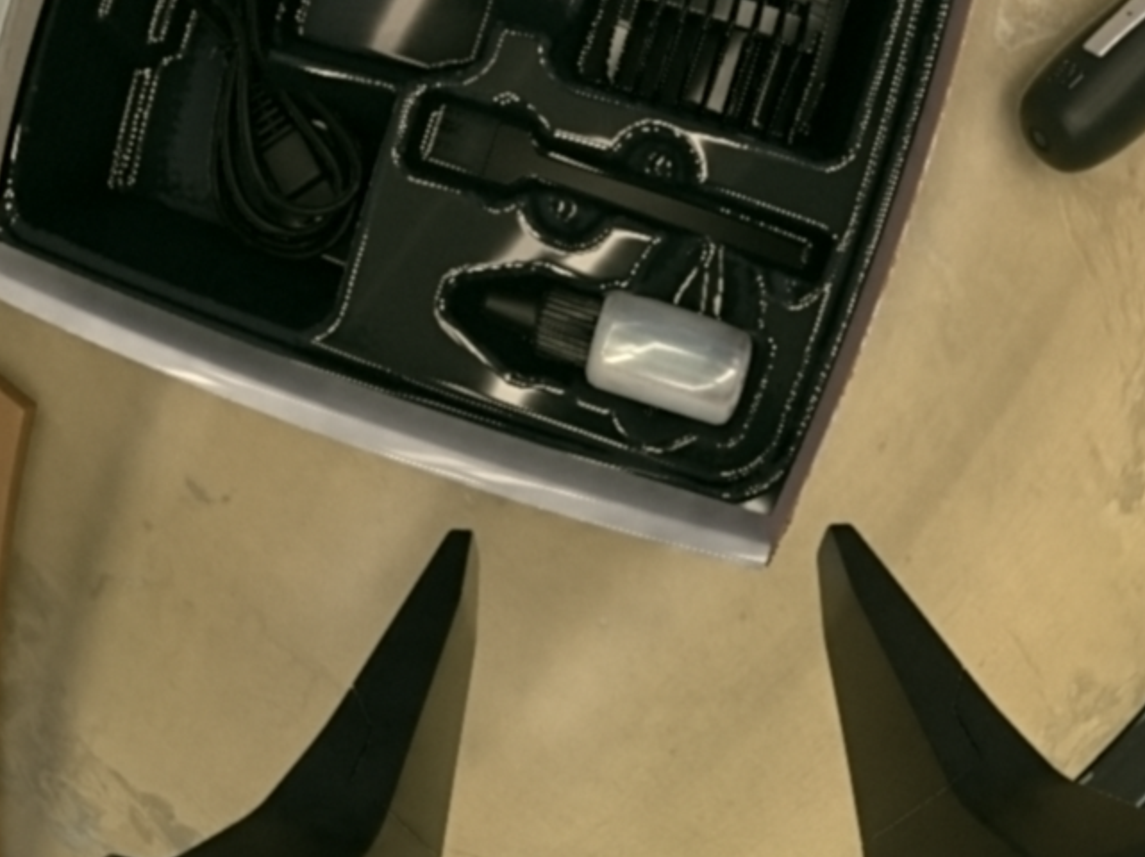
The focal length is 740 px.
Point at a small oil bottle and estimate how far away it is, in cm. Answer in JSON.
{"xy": [704, 370], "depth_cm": 14.3}
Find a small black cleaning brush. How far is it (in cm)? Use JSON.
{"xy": [520, 149], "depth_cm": 14.5}
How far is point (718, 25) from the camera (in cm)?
15.3
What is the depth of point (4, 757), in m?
0.246
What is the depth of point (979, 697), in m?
0.083
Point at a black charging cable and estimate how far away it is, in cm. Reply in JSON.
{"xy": [293, 191], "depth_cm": 16.9}
